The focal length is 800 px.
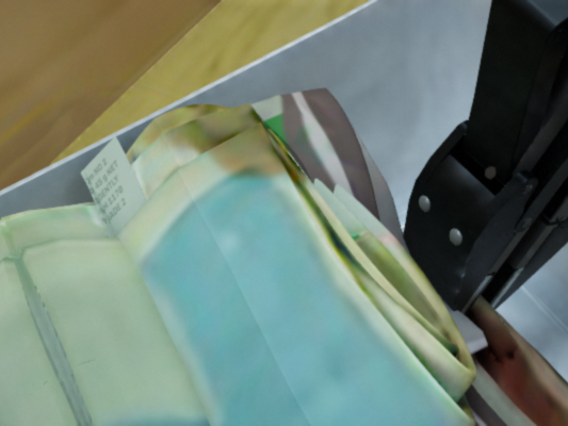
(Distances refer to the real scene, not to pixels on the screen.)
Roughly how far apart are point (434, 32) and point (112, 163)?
142mm

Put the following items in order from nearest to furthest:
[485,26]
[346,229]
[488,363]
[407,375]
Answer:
[407,375]
[346,229]
[488,363]
[485,26]

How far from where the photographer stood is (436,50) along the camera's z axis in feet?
1.045

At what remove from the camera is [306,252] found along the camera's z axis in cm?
19.8

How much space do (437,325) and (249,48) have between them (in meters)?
0.296

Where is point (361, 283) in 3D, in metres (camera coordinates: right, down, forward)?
(0.019, 0.017, 0.193)

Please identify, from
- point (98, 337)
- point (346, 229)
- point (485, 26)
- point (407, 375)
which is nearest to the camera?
point (407, 375)

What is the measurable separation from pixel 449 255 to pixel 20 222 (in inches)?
4.65

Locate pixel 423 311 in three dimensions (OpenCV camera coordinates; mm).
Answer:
(35, 24, 198)

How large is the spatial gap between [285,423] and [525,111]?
0.296 feet

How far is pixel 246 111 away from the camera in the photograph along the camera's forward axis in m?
0.238

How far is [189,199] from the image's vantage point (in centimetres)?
22.0

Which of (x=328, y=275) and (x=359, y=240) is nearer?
(x=328, y=275)

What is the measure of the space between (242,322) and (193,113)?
79 millimetres

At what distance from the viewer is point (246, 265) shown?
7.95 inches

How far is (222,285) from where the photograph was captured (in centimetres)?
20.3

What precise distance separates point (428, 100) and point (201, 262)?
16.2 cm

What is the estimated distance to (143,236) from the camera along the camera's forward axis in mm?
226

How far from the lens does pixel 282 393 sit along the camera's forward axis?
0.587 ft

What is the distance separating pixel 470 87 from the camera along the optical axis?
12.85 inches

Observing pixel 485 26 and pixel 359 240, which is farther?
pixel 485 26

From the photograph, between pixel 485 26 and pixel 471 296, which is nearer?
pixel 471 296

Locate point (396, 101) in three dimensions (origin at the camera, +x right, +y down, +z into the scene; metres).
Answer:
(0.047, -0.046, 0.333)
